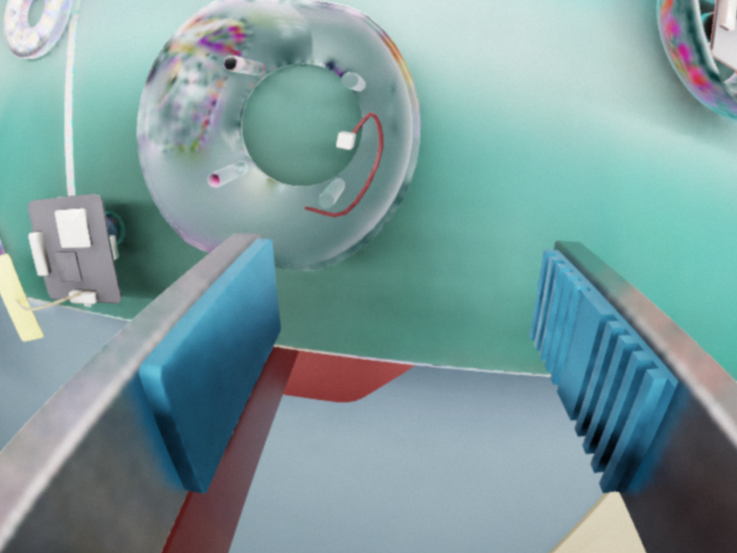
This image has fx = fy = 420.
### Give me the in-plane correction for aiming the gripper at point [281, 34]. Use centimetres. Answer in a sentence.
The planar move that aligns the end effector with point [281, 34] is 3.6 cm left and 6.0 cm up.

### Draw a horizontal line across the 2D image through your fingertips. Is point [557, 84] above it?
Yes.

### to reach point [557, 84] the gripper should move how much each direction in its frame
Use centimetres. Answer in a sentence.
The hand-frame displacement from the fingertips to point [557, 84] is 4.9 cm right, 4.7 cm up and 5.6 cm forward.

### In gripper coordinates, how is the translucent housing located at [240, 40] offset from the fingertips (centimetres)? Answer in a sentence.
For the jaws to reach the translucent housing located at [240, 40], they need to travel 4.7 cm left, 5.8 cm up and 4.1 cm forward.

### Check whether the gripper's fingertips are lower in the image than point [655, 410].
No.

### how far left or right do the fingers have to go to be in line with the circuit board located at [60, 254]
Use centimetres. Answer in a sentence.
Relative to the jaws, the side-to-side position of the circuit board located at [60, 254] is 11.8 cm left.

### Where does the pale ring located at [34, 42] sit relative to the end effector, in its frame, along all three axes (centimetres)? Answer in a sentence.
The hand-frame displacement from the fingertips to the pale ring located at [34, 42] is 14.4 cm left, 8.0 cm up and 5.0 cm forward.

